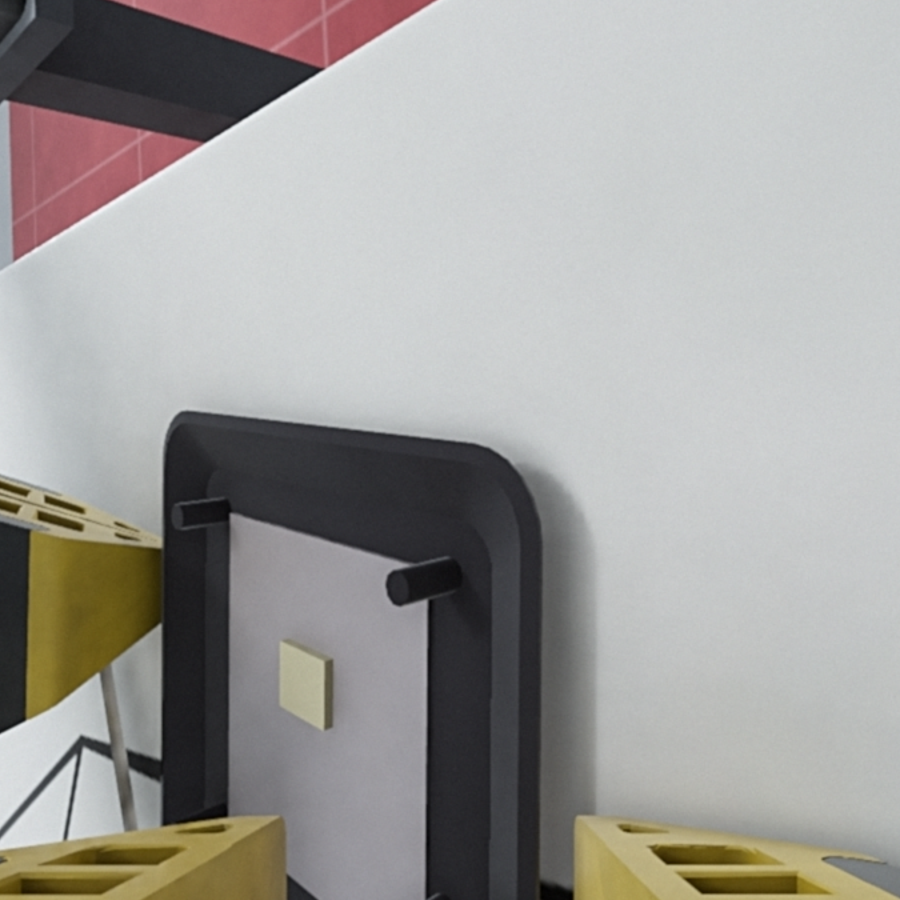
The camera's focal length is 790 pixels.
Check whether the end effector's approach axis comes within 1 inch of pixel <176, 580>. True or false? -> False.
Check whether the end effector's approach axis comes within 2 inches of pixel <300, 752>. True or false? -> True.
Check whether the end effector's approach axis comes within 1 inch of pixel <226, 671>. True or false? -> False.
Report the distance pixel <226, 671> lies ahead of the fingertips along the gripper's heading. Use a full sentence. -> Along where the gripper points, the separation between its tips and pixel <226, 671> is 6.2 centimeters.
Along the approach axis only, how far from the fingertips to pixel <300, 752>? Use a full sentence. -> Only counting the approach direction, pixel <300, 752> is forward of the fingertip plane by 4.1 centimeters.
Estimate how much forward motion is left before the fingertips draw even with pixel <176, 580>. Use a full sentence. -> Along where the gripper points, the separation between its tips and pixel <176, 580> is 7.1 centimeters.
